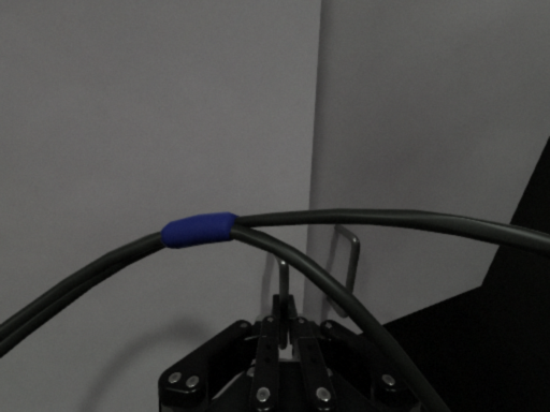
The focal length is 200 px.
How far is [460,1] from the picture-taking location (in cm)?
17.3

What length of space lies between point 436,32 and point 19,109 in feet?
0.981

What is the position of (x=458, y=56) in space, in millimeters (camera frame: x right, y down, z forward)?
(174, -142, 191)

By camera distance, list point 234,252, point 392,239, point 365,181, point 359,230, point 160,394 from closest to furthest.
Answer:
point 160,394 → point 234,252 → point 365,181 → point 359,230 → point 392,239

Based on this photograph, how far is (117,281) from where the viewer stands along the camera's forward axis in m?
0.150

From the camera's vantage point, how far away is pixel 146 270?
154 mm

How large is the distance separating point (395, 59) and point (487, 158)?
0.666ft

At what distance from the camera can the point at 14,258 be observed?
125 mm

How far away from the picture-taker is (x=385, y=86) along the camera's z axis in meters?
0.176

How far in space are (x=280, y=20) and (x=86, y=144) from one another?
139 millimetres

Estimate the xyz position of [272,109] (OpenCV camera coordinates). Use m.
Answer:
(-0.002, -0.068, 0.143)

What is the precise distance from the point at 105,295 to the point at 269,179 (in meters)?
0.150

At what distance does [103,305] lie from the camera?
15.3cm

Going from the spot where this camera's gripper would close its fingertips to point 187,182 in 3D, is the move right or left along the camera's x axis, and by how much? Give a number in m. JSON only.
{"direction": "left", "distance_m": 0.069}

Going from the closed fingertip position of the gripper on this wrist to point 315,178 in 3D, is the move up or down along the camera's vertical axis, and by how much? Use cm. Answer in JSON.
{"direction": "up", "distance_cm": 11.7}

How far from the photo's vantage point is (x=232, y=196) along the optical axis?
0.155 meters

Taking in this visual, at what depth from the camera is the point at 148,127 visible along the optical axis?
124mm

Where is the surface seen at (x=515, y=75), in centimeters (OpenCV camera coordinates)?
(26.9, -14.6, 22.6)

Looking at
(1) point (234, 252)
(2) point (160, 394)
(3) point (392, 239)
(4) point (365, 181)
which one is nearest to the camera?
(2) point (160, 394)

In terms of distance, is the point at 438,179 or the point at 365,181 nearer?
the point at 365,181

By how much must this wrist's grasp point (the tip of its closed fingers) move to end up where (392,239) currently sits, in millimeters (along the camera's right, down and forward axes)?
(139, -50, 64)

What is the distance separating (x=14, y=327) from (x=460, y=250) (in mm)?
457

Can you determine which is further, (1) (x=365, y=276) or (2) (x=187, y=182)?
(1) (x=365, y=276)

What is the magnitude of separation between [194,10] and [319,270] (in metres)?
0.150

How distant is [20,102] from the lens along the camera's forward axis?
103 millimetres

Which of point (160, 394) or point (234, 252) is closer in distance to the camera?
point (160, 394)

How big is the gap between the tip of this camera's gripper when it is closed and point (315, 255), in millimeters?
60
